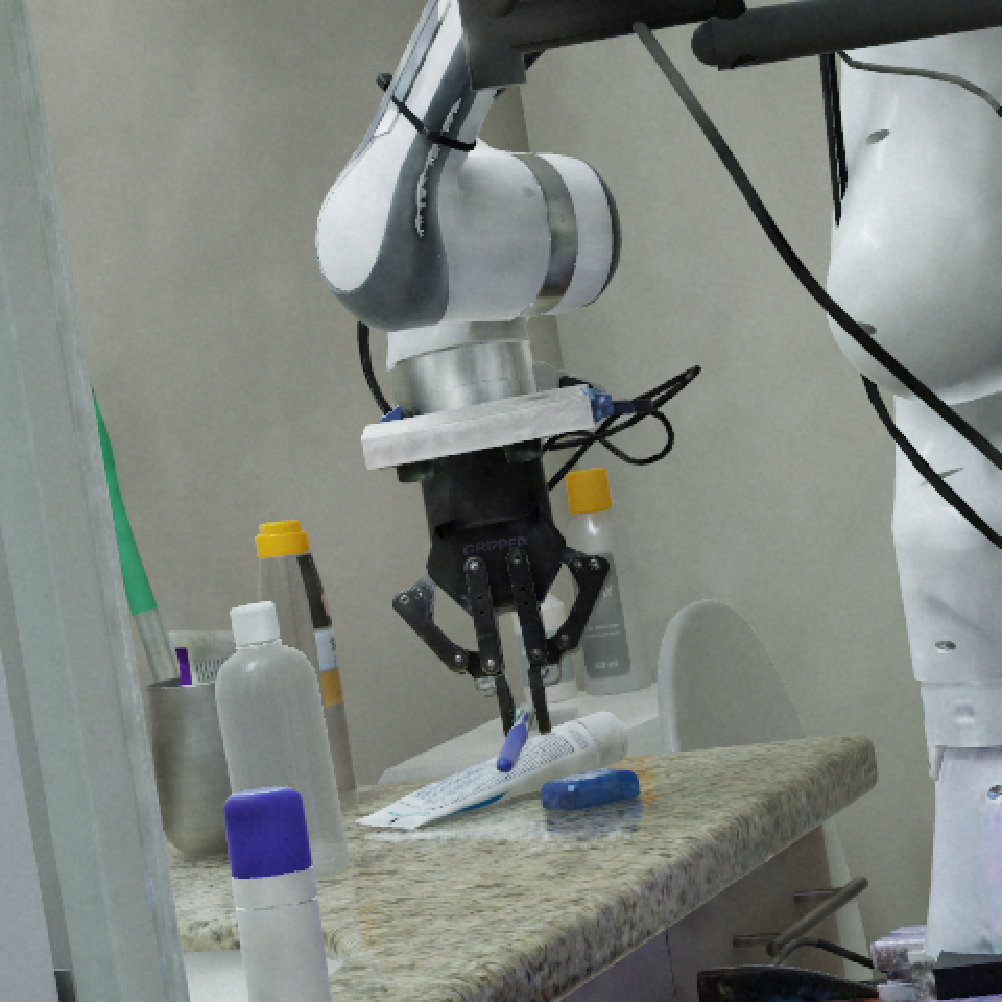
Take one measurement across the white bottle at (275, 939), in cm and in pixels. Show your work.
True size ≈ 3.7 cm
Opposite edges: (240, 945), (323, 933)
Size in pixels = √((323 - 240)² + (945 - 933)²) = 84 px
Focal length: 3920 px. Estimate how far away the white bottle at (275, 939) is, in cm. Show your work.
Depth = focal length × true size / size in pixels = 3920 × 3.7 / 84 = 172.7 cm
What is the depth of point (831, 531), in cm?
372.7
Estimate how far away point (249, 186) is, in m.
3.181
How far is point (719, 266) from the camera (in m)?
3.746
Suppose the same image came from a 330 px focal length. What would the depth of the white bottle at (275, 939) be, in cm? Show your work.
Depth = focal length × true size / size in pixels = 330 × 3.7 / 84 = 14.5 cm
